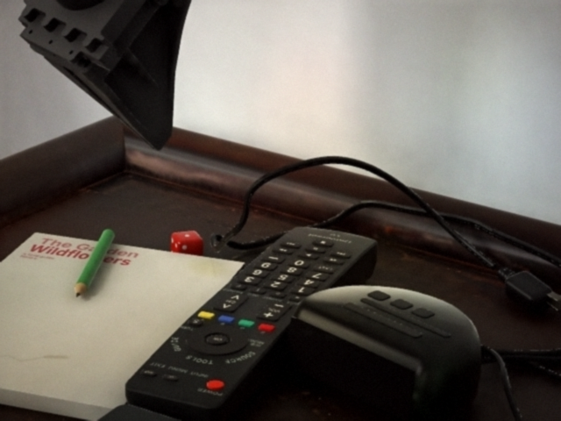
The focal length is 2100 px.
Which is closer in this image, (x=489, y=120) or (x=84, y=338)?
(x=84, y=338)

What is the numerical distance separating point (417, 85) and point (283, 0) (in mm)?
102

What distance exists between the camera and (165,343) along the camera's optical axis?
1004 millimetres

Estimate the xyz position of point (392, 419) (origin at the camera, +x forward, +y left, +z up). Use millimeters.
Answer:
(985, -52, -98)

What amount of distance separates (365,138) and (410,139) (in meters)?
0.032

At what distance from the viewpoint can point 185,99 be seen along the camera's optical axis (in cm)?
133.8

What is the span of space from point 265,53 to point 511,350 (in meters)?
0.327

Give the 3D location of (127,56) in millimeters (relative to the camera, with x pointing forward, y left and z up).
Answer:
(1070, 78, 78)

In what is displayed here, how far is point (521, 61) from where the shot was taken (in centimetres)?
119.2

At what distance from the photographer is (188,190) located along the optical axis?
4.144 feet

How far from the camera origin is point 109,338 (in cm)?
103.8

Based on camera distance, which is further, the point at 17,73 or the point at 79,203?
the point at 17,73

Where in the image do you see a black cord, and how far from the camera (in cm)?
(266, 177), 109.0 cm

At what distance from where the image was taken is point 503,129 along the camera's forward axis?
121.1 centimetres

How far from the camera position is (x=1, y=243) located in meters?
1.175

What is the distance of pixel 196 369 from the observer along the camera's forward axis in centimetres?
98.2

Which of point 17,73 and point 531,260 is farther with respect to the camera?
point 17,73

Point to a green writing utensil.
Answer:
(88, 270)

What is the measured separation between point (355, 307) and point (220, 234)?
0.548 feet
